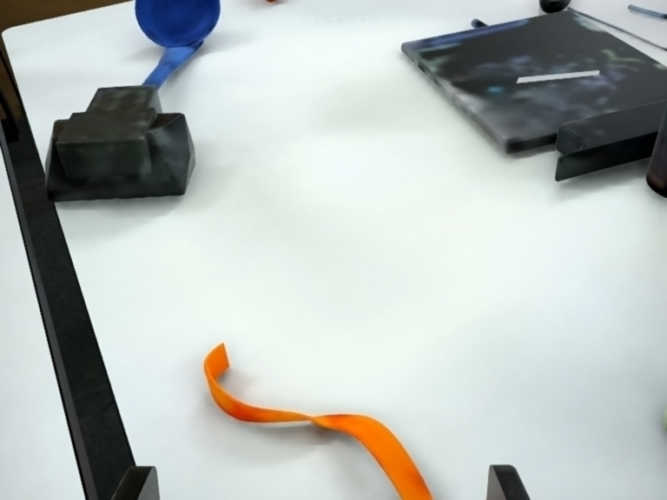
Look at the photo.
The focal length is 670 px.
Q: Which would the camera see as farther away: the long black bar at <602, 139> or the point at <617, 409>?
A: the long black bar at <602, 139>
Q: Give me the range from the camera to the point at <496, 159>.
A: approximately 47.9 cm
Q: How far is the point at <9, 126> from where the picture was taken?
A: approximately 70.3 cm
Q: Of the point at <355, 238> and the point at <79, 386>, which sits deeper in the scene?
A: the point at <79, 386>
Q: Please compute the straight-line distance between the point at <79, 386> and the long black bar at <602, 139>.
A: approximately 114.1 cm
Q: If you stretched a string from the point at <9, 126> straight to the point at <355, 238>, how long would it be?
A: approximately 47.1 cm
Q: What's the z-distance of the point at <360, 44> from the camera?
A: approximately 64.6 cm
